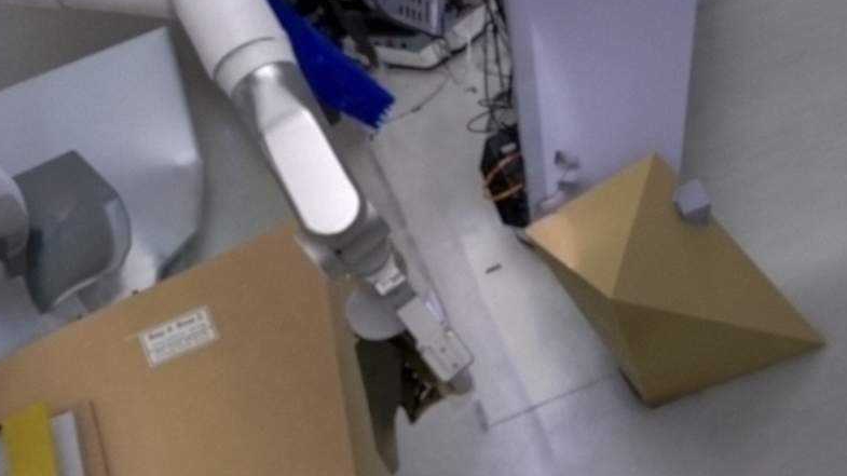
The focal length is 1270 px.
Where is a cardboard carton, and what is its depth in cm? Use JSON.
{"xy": [724, 317], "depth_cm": 172.4}
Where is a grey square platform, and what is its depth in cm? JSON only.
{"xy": [44, 462], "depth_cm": 152.0}
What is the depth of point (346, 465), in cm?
156.5
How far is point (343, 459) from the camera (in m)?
1.57
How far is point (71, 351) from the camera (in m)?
1.67
